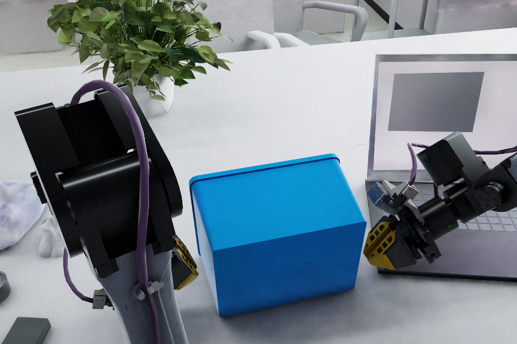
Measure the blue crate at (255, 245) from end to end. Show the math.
Real size: about 27.0 cm
Edges: (197, 249), (362, 213)
Apparent size = sqrt((362 - 197)^2 + (249 - 213)^2) = 169 px
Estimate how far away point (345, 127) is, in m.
1.207
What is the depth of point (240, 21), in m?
2.163
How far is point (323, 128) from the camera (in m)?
1.204
